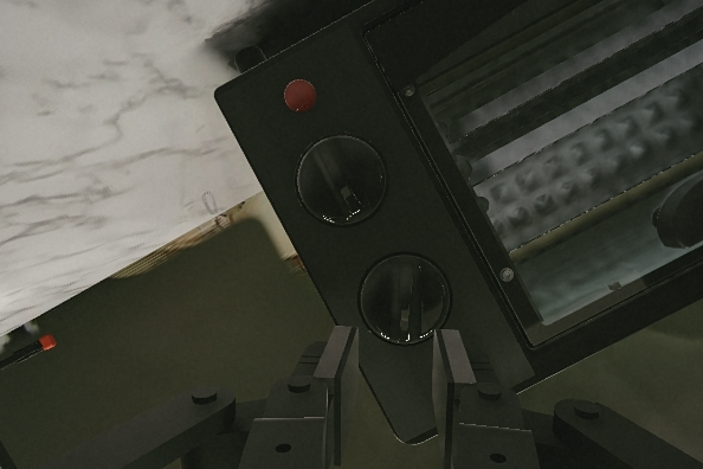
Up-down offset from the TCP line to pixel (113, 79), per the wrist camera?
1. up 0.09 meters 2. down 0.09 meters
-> 1
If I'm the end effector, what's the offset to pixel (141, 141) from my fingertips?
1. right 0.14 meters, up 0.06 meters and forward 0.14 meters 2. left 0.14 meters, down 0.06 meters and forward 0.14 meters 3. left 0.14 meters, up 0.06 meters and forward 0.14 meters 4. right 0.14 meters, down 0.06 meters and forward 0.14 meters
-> 3
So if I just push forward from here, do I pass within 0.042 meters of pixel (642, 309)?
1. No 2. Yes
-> 1
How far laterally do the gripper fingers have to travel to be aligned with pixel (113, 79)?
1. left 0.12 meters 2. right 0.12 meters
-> 1
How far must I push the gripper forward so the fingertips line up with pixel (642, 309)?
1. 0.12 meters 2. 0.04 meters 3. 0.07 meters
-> 3
